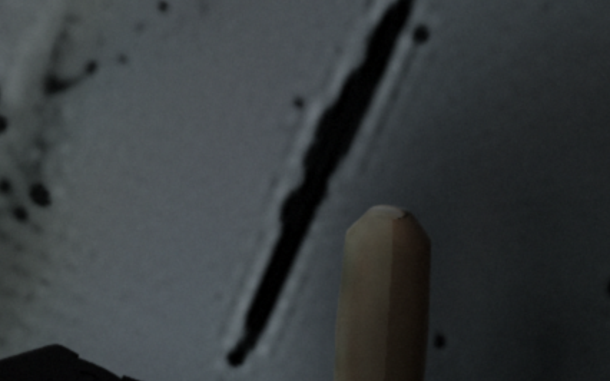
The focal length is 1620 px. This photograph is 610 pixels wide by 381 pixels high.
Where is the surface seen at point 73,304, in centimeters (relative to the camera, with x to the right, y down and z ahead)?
(-3.5, 1.7, 24.2)

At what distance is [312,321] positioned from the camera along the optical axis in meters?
0.238

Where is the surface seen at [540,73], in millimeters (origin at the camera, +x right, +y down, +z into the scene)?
(32, -16, 224)

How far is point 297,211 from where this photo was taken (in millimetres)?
233

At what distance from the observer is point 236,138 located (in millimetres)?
231

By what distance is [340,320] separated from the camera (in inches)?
7.38

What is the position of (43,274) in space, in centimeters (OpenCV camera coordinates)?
(-3.9, 1.2, 24.1)

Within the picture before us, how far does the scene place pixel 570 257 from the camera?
0.756ft

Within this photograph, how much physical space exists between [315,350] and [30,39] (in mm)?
61

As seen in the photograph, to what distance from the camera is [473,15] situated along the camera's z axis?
0.222 metres

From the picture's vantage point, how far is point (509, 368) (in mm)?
236

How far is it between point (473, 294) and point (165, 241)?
45 millimetres

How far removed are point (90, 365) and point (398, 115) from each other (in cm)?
6.2

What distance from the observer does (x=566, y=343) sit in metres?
0.234

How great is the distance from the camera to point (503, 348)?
0.773ft

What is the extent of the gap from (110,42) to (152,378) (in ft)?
0.168
